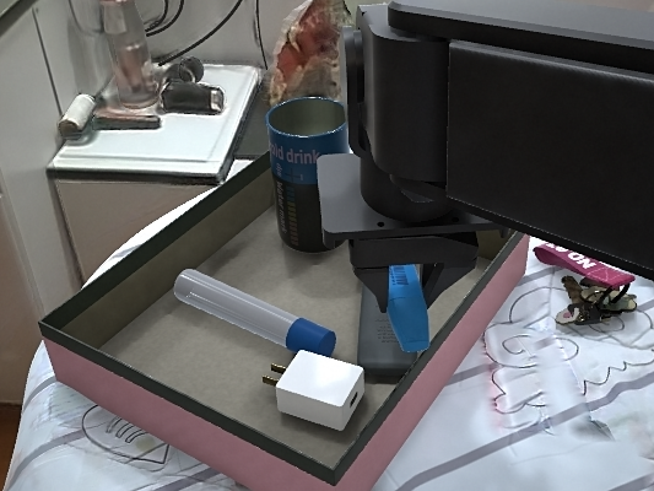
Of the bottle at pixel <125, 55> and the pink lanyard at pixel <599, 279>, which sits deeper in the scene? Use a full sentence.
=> For the bottle at pixel <125, 55> versus the pink lanyard at pixel <599, 279>, the deeper object is the bottle.
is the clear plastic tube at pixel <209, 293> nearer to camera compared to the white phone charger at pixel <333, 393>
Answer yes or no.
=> no
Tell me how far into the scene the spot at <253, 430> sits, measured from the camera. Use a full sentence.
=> The picture puts the spot at <253, 430> at a depth of 46.8 centimeters.
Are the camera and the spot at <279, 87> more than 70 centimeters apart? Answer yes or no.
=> yes
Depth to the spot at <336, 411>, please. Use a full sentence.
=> By my estimate, the spot at <336, 411> is 52.7 centimeters from the camera.
